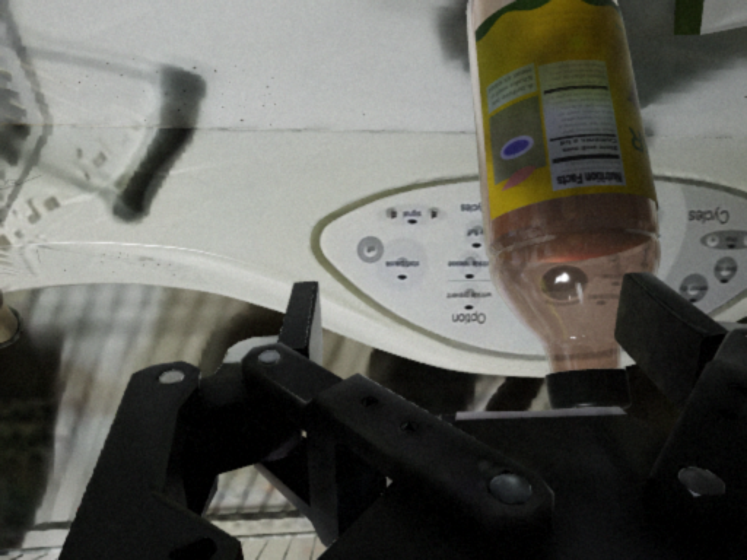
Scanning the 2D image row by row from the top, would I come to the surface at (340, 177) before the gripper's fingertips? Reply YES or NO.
YES
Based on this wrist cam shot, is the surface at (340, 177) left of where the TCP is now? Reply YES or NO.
YES
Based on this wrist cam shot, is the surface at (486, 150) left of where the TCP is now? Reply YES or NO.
NO
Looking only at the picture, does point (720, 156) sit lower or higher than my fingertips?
Higher
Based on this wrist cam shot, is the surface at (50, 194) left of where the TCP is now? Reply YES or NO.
YES
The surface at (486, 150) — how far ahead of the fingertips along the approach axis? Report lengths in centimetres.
About 7.0 centimetres
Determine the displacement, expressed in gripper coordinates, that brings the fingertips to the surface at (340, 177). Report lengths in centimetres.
4.0 centimetres left, 2.1 centimetres down, 22.1 centimetres forward
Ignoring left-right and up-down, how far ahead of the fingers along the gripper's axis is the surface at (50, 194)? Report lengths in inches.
About 8.1 inches
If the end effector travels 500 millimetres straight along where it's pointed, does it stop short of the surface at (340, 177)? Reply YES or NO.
NO
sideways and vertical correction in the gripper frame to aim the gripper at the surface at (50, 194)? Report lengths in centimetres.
22.3 centimetres left, 2.6 centimetres down
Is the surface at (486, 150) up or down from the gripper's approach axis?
Up
